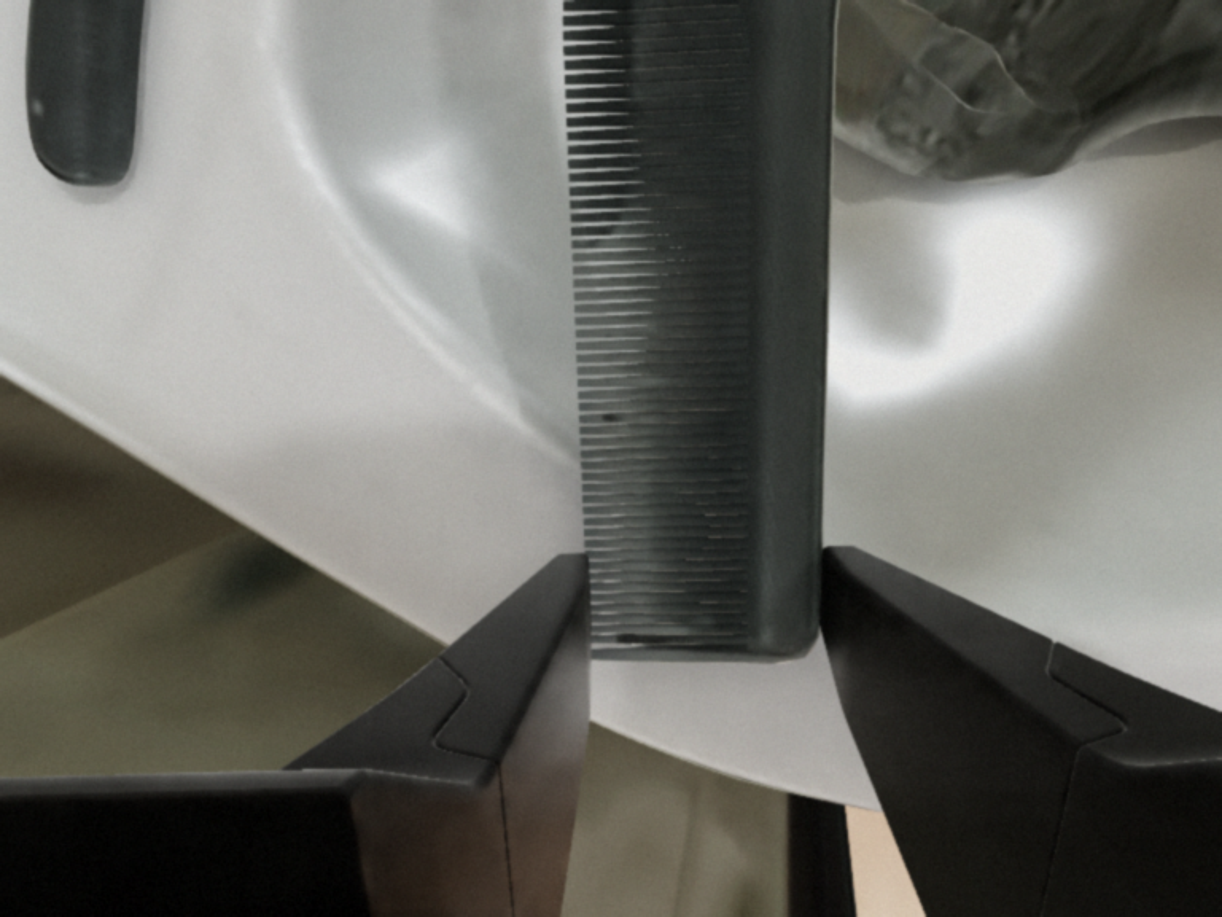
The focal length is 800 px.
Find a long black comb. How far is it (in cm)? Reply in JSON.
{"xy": [758, 454], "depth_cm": 10.1}
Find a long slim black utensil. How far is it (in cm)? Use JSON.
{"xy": [77, 134], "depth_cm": 12.3}
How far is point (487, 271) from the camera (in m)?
0.156
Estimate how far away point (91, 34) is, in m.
0.119
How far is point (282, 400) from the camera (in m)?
0.135
